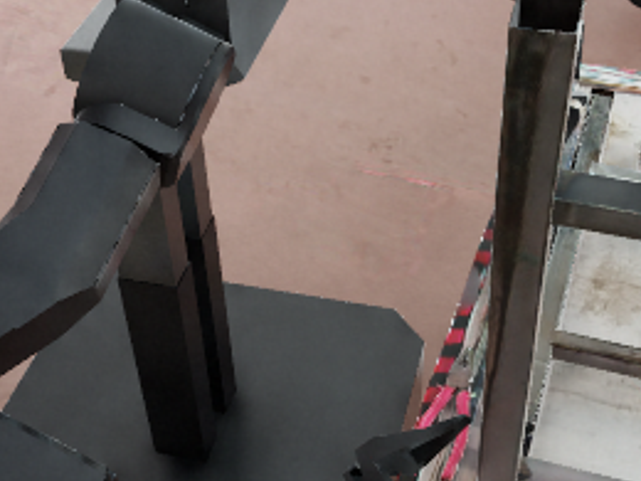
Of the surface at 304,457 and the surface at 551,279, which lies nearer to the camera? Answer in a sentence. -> That's the surface at 551,279.
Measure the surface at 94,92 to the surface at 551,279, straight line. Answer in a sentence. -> I get 2.0 ft.
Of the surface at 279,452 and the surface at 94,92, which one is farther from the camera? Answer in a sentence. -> I think the surface at 279,452.
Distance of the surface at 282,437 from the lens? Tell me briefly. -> Looks like 5.1 ft.
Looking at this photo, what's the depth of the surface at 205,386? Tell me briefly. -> 4.8 ft from the camera.
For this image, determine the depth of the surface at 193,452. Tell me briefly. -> About 5.0 ft from the camera.
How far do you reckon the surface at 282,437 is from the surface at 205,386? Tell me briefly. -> 0.5 ft or so.
